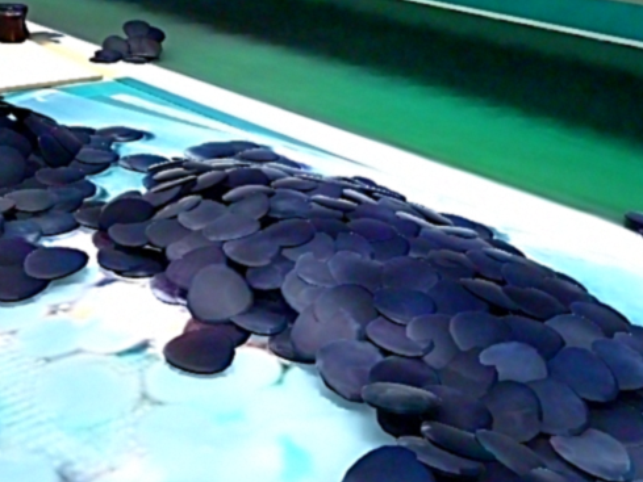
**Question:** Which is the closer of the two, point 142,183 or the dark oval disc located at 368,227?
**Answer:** dark oval disc located at 368,227

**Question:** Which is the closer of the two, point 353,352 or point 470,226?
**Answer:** point 353,352

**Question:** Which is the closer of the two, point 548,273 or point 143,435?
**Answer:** point 143,435

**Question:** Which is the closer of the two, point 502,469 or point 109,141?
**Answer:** point 502,469

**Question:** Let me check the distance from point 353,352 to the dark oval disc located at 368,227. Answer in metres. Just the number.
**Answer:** 0.061

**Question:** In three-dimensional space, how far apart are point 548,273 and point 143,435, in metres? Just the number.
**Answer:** 0.146

